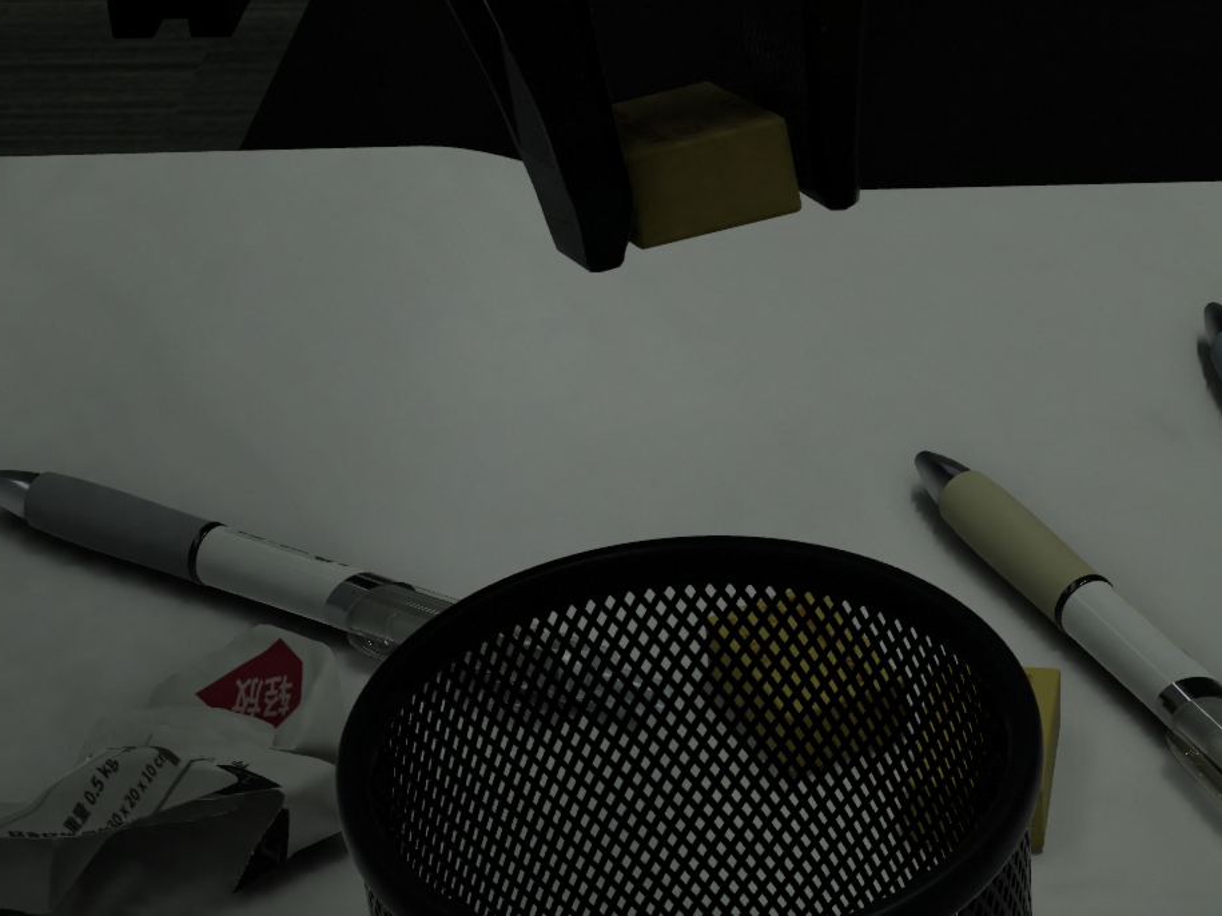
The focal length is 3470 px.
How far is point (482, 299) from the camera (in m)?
0.707
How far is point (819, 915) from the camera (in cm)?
46.9
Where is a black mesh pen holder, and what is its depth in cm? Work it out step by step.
Pixel: (370, 804)
Endpoints: (344, 725), (1041, 725)
Size in the image = 1041 - 344 = 697 px
True size ≈ 8.2 cm
Depth = focal length * true size / size in the image = 3470 * 8.2 / 697 = 40.8 cm
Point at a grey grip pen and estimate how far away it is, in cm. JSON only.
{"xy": [369, 616], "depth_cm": 59.9}
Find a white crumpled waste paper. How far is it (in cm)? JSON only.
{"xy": [182, 776], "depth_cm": 53.6}
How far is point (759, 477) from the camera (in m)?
0.643
